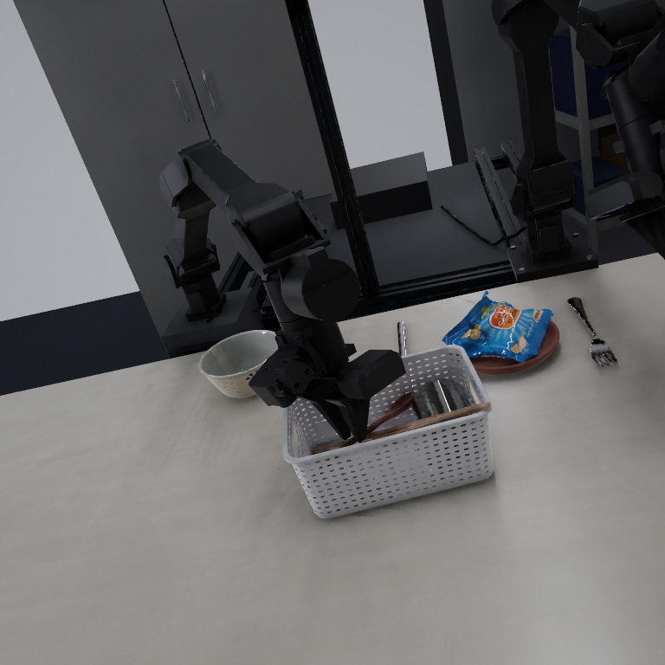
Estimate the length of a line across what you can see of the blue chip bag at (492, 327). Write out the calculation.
True size ≈ 10.6 cm
Edges: (462, 319), (541, 342)
Size in pixels = √((541 - 462)² + (342 - 319)²) = 82 px
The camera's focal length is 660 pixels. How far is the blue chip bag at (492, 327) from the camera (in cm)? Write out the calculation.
Distance = focal length · true size / size in pixels = 660 · 10.6 / 82 = 85.3 cm
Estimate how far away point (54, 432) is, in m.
1.024
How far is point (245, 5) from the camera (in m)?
2.148
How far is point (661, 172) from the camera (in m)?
0.648
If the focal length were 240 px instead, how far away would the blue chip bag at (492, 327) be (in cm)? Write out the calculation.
Distance = focal length · true size / size in pixels = 240 · 10.6 / 82 = 31.0 cm
